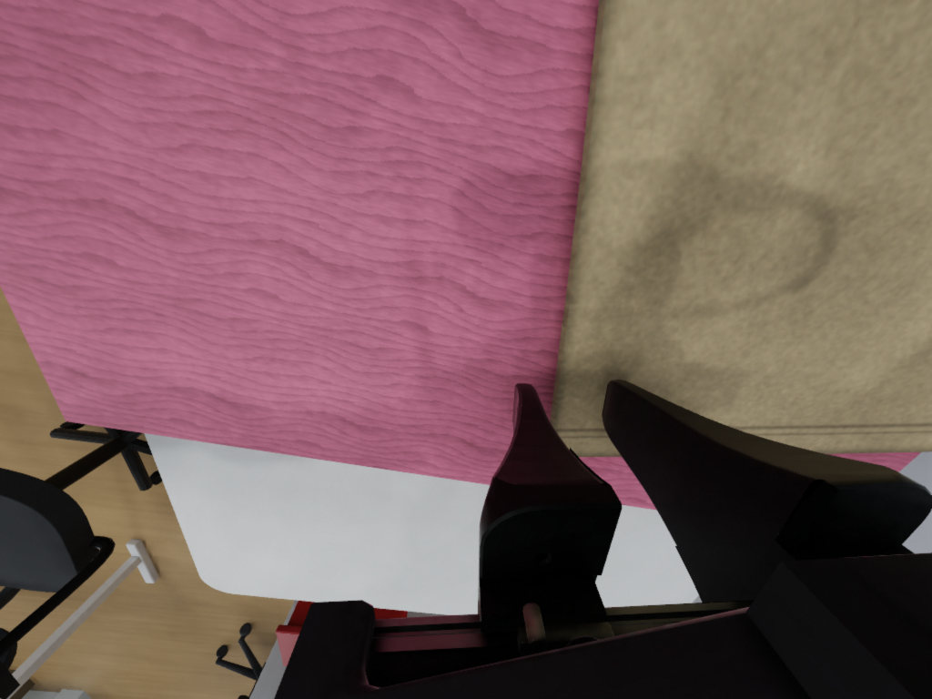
**How far is the spot at 493,213 beyond where the jaws currently end, along the gripper axis?**
1.5 centimetres

**Along the approach direction, how far must the gripper still advance to reach the spot at 735,401?**
0.7 centimetres

**Is the spot at 735,401 rightward of where the gripper currently is?
A. Yes
B. No**
A. Yes

**Lateral offset, tool tip to the spot at 493,213?
A. right 3.2 centimetres
B. left 3.2 centimetres**
B. left 3.2 centimetres

**How should the TCP move, along its own three axes, to reach the spot at 698,369?
A. right 6.3 centimetres; up 0.9 centimetres; forward 0.8 centimetres
B. left 6.3 centimetres; up 0.9 centimetres; forward 0.8 centimetres**
A. right 6.3 centimetres; up 0.9 centimetres; forward 0.8 centimetres

**The spot at 493,213 relative to the end effector axis, up/down, as seen from the wrist camera?
A. up 7.3 centimetres
B. down 7.3 centimetres**
A. up 7.3 centimetres

